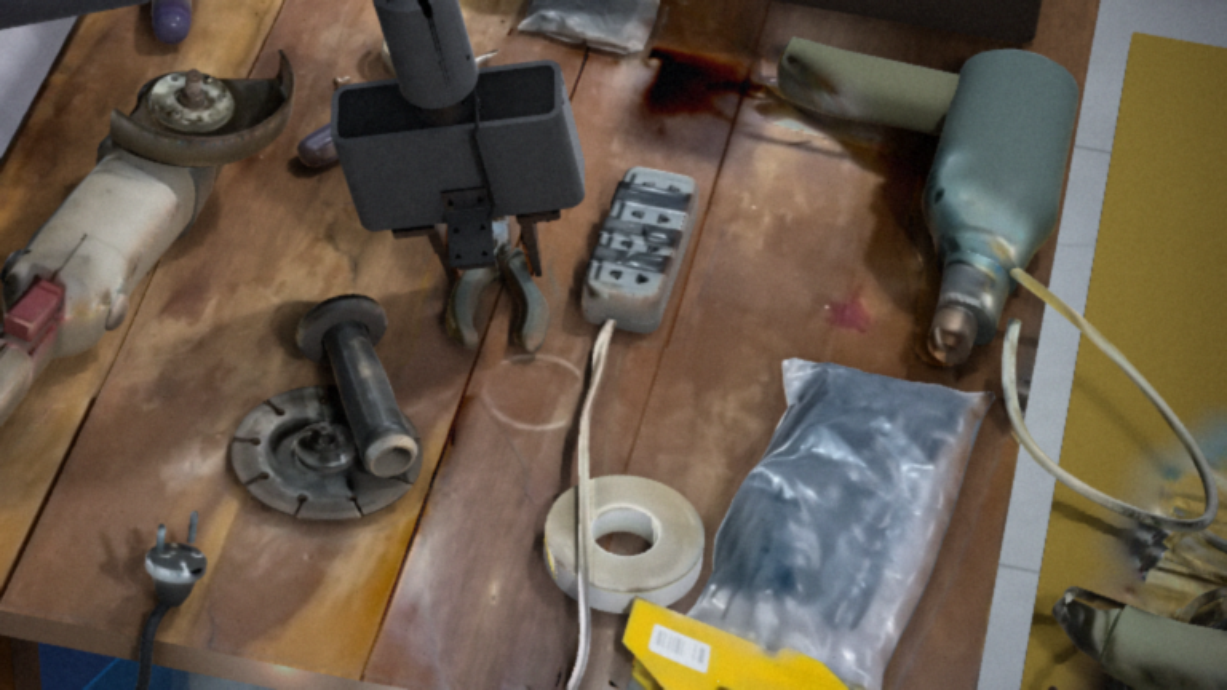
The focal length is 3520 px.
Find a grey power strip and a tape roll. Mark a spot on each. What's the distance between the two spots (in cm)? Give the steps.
Grey power strip: pixel (625, 264), depth ≈ 217.4 cm
Tape roll: pixel (684, 553), depth ≈ 200.9 cm
Offset across the image ≈ 17.2 cm
Depth offset = 217.4 - 200.9 = 16.5 cm
Total distance = √(offset across the image² + depth offset²) = √(17.2² + 16.5²) = 23.8 cm
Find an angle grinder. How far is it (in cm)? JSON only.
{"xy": [127, 227], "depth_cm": 212.2}
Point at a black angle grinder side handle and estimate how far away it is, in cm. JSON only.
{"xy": [353, 364], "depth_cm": 207.9}
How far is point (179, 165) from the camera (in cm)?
215.8
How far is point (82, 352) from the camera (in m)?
2.108
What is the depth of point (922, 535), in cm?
203.8
